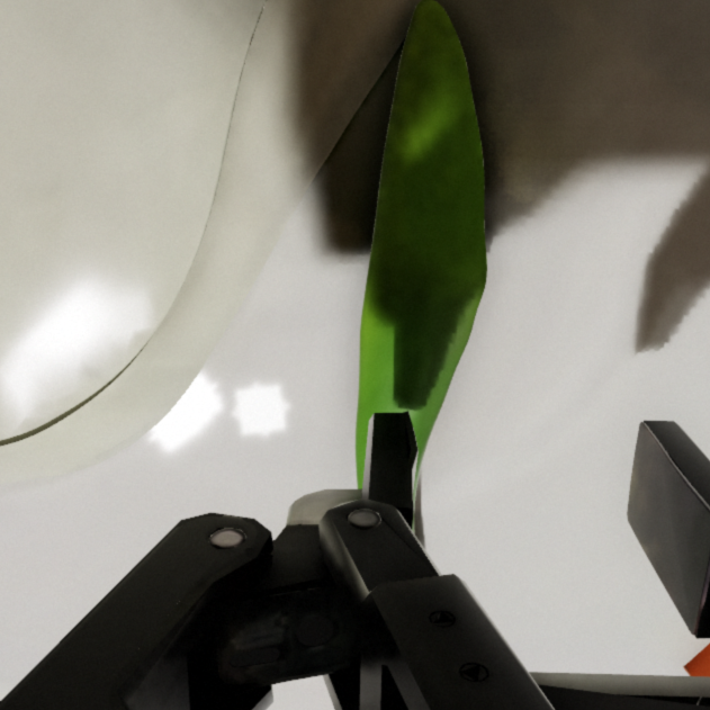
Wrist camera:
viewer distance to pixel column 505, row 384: 20.4 cm
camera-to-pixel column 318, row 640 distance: 12.1 cm
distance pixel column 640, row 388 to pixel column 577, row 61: 7.4 cm
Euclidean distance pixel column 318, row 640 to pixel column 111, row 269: 9.6 cm
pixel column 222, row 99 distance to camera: 17.4 cm
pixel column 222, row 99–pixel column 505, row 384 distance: 8.6 cm
